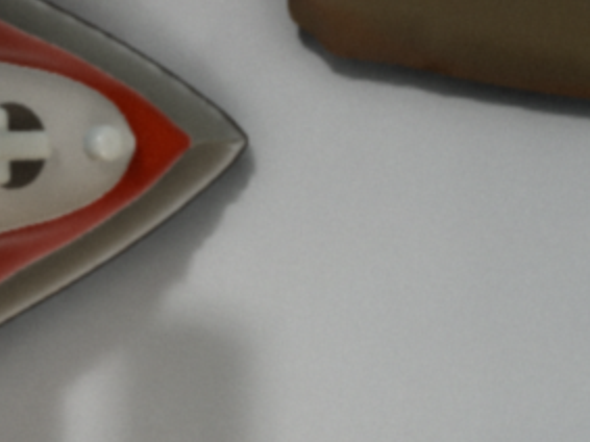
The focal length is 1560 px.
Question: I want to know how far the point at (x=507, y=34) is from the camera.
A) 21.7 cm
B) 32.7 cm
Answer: B)

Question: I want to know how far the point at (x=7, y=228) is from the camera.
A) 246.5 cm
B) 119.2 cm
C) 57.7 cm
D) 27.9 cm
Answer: D)

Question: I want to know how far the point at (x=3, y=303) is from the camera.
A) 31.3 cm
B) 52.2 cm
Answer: A)

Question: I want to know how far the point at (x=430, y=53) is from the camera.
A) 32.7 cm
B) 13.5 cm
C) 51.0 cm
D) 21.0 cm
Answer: A)

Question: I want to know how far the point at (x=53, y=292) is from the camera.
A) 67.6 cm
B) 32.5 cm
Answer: B)

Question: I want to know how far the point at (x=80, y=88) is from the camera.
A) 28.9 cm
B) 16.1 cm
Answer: A)

